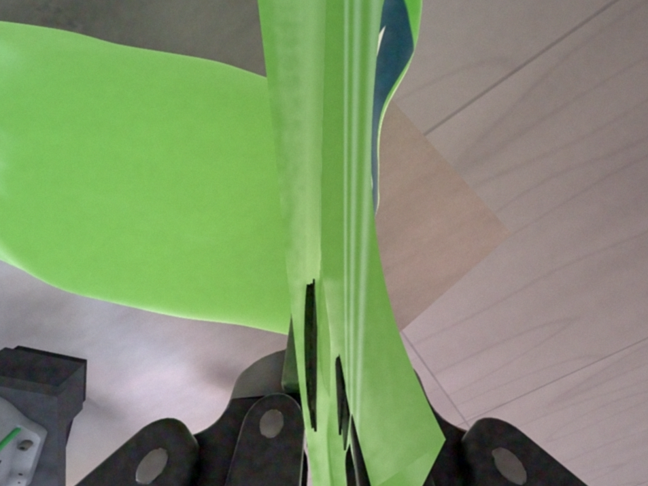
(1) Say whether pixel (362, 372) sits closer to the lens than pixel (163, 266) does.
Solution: Yep.
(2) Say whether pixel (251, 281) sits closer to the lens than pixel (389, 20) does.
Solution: Nope.
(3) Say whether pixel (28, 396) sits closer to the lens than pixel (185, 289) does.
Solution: Nope.
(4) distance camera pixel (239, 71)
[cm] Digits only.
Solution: 17
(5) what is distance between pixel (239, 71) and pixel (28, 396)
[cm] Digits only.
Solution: 47
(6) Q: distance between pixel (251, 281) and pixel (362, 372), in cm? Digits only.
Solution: 14
